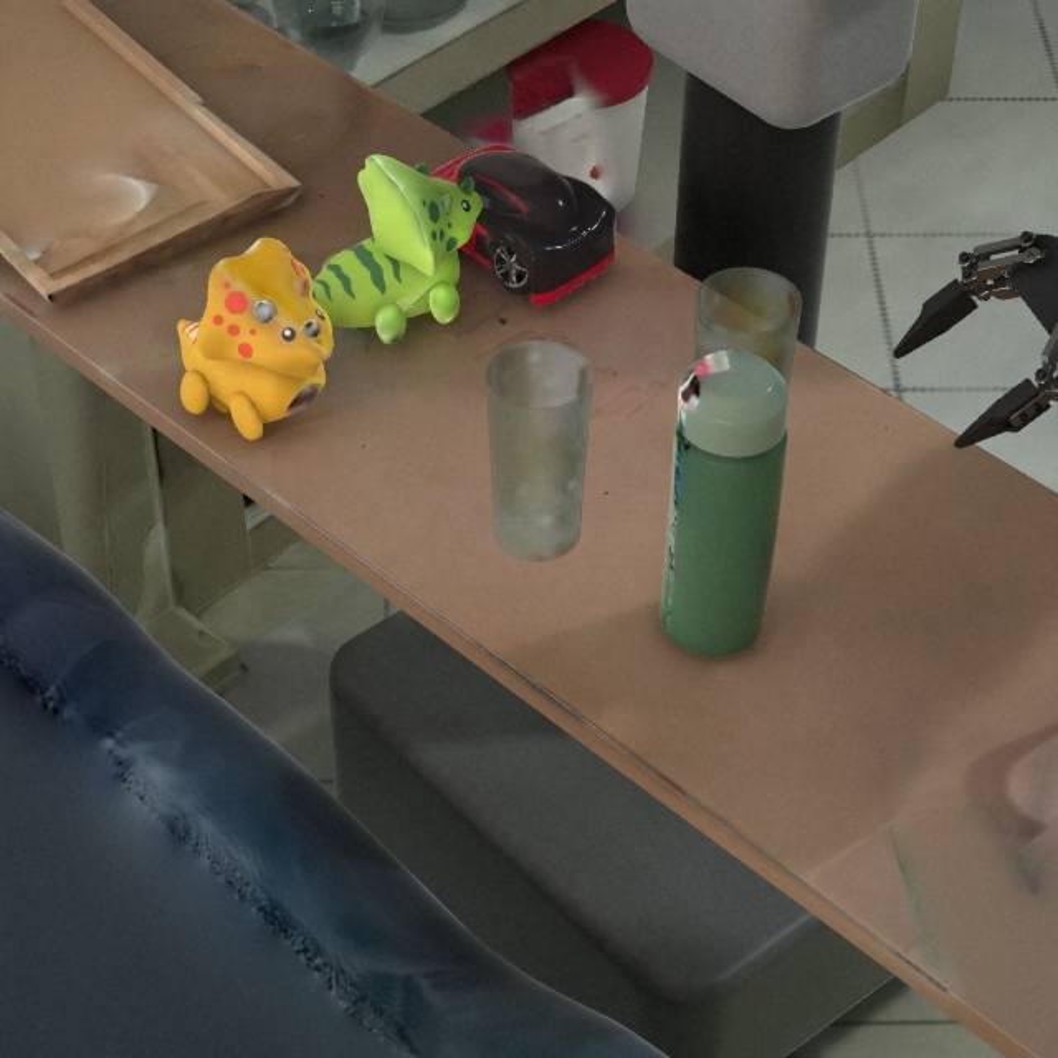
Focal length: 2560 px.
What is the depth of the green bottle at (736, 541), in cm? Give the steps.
True size ≈ 6.9 cm
Endpoints: (666, 535), (775, 545)
Apparent size = √((775 - 666)² + (545 - 535)²) = 109 px
Distance from the camera = focal length × true size / apparent size = 2560 × 6.9 / 109 = 162.1 cm
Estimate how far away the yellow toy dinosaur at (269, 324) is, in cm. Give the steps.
True size ≈ 12.4 cm
Endpoints: (216, 408), (306, 268)
Apparent size = √((306 - 216)² + (408 - 268)²) = 166 px
Distance from the camera = focal length × true size / apparent size = 2560 × 12.4 / 166 = 191.2 cm
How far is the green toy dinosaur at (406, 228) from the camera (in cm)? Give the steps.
True size ≈ 12.3 cm
Endpoints: (375, 327), (427, 165)
Apparent size = √((427 - 375)² + (327 - 165)²) = 170 px
Distance from the camera = focal length × true size / apparent size = 2560 × 12.3 / 170 = 185.2 cm
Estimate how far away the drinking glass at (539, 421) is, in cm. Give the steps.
True size ≈ 15.2 cm
Endpoints: (539, 340), (539, 561)
Apparent size = 561 - 340 = 221 px
Distance from the camera = focal length × true size / apparent size = 2560 × 15.2 / 221 = 176.1 cm
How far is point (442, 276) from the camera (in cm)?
187.1
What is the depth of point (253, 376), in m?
1.766
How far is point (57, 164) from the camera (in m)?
2.027
